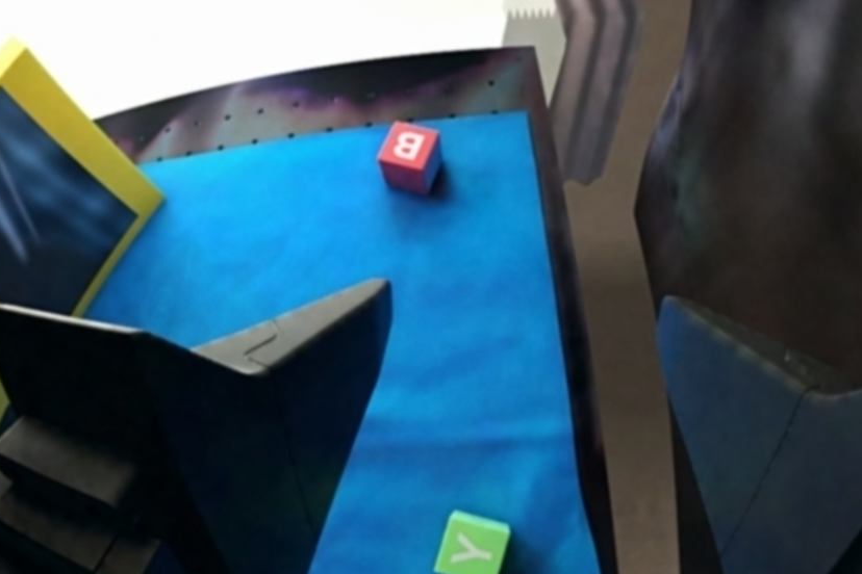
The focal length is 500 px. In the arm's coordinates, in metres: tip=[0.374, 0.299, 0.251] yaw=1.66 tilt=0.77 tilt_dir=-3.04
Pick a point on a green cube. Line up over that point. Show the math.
Green cube: at (470, 554)
Where the gripper would land: (505, 399)
Gap right in the picture ≈ -0.013 m
Gap up in the picture ≈ -0.081 m
Picture right, in the arm's axes = (cos(yaw), sin(yaw)) = (cos(1.66), sin(1.66)) = (-0.089, 0.996)
Picture up, in the arm's axes = (-sin(yaw), cos(yaw)) = (-0.996, -0.089)
Move = gap right × picture right + gap up × picture up = -0.013 × (-0.089, 0.996) + (-0.081) × (-0.996, -0.089) = (0.082, -0.006) m
Goal = tip + move = (0.374, 0.299) + (0.082, -0.006) = (0.456, 0.293) m
Length of the move = √(0.082² + (-0.006)²) = 0.082 m
Lined up before moving (within 0.02 m)? 0.082 ≥ 0.02, so no
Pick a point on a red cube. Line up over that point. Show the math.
Red cube: at (416, 171)
Where the gripper would land: (505, 399)
Gap right in the picture ≈ -0.059 m
Gap up in the picture ≈ 0.126 m
Picture right, in the arm's axes = (cos(yaw), sin(yaw)) = (cos(1.66), sin(1.66)) = (-0.089, 0.996)
Picture up, in the arm's axes = (-sin(yaw), cos(yaw)) = (-0.996, -0.089)
Move = gap right × picture right + gap up × picture up = -0.059 × (-0.089, 0.996) + 0.126 × (-0.996, -0.089) = (-0.120, -0.070) m
Goal = tip + move = (0.374, 0.299) + (-0.120, -0.070) = (0.254, 0.229) m
Length of the move = √((-0.120)² + (-0.070)²) = 0.139 m
Lined up before moving (within 0.02 m)? 0.139 ≥ 0.02, so no
